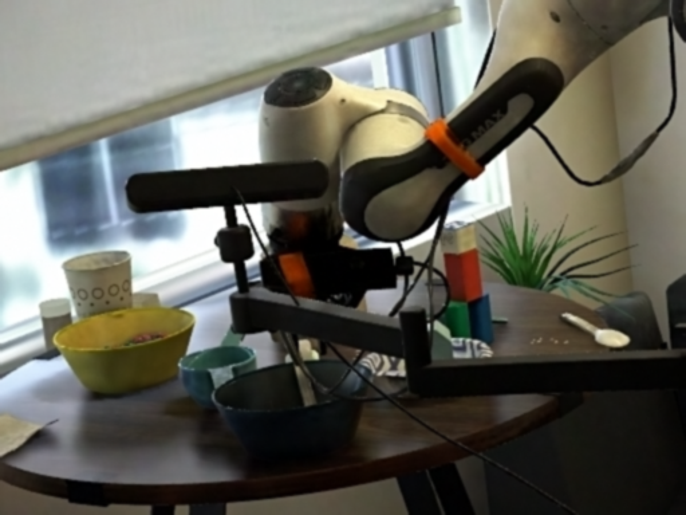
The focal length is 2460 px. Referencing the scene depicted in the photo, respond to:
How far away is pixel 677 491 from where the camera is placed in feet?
13.83

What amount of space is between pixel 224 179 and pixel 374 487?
2.18 meters

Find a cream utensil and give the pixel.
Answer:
[604,337]

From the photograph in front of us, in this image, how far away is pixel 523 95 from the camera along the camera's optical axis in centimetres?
239.2

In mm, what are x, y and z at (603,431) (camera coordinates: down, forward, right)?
(283, 4008, 425)

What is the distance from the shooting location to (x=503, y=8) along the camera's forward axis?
2.43 metres

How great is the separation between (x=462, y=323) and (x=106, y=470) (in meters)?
0.49

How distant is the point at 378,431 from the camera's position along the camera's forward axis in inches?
105.40

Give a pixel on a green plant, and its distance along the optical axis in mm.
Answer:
(525, 276), 4002 mm

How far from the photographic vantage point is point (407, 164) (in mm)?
2415

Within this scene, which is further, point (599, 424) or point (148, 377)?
point (599, 424)

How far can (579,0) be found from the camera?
2.38 meters

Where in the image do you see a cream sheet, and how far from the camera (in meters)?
(18, 429), 2.849 meters

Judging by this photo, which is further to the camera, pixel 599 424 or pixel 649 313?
pixel 649 313

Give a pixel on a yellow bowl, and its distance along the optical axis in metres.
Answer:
(91, 334), 3.041 metres

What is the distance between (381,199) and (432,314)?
0.460 feet

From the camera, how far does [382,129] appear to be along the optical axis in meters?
2.47

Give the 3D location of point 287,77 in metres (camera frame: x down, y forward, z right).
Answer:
(-0.183, 2.497, -0.057)

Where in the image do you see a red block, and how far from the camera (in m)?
(470, 276), 2.907 m

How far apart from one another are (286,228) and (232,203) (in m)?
0.44

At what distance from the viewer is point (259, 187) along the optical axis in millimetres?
2099

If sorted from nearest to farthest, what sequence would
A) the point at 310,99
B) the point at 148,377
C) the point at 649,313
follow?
the point at 310,99 < the point at 148,377 < the point at 649,313
